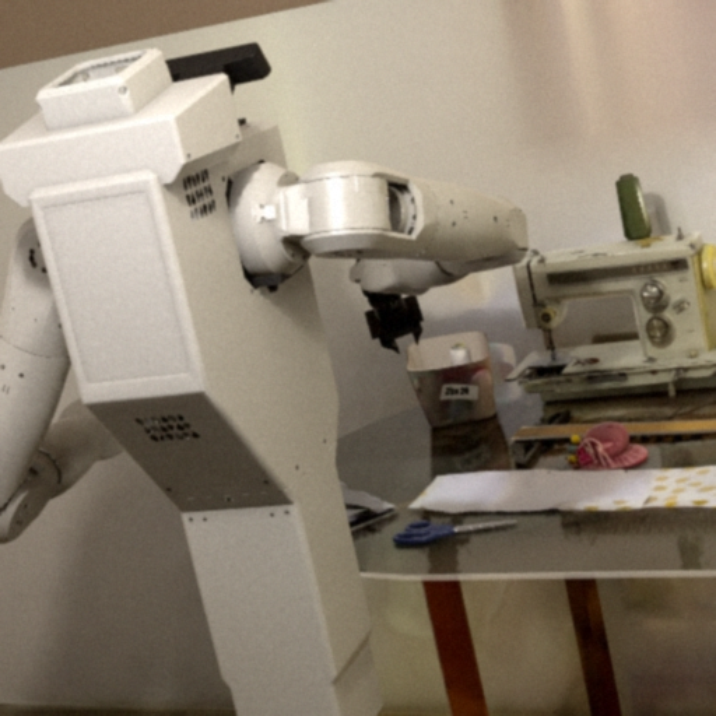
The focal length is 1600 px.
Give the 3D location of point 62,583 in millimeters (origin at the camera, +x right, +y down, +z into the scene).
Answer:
(-735, 561, 3984)

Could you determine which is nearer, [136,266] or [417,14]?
[136,266]

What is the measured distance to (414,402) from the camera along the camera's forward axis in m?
3.394

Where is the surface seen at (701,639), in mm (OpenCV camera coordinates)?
(703, 577, 3282)

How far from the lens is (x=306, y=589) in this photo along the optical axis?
7.249 feet

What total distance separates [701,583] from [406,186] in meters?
1.390

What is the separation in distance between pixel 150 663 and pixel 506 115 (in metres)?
1.682

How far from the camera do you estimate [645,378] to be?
2.856m

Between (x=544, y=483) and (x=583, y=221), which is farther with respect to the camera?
(x=583, y=221)

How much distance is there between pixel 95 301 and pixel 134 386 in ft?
0.384

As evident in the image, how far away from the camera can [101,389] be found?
2025 mm

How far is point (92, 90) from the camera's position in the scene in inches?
76.08

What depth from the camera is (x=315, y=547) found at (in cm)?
221.5

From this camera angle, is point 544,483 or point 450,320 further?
point 450,320

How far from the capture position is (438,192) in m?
2.200

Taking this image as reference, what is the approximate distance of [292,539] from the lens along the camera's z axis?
2.193 m

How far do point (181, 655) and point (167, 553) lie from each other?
10.68 inches
